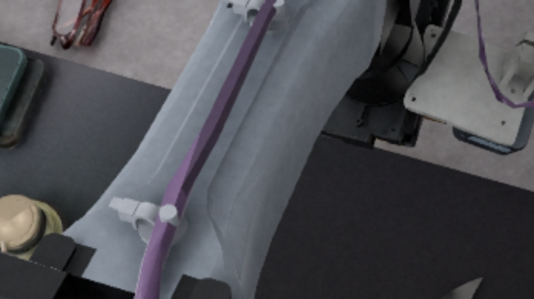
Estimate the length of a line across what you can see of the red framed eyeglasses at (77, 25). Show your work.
Real size: about 3.7 cm
Edge pixels: (52, 25), (100, 25)
Size in pixels = 100 - 52 = 48 px
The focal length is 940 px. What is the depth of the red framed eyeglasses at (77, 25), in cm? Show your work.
Depth = focal length * real size / size in pixels = 940 * 3.7 / 48 = 72.5 cm
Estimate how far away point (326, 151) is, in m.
0.683
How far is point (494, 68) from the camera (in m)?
0.549
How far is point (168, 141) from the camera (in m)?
0.316
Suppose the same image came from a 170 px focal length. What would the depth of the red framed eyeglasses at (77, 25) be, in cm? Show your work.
Depth = focal length * real size / size in pixels = 170 * 3.7 / 48 = 13.1 cm
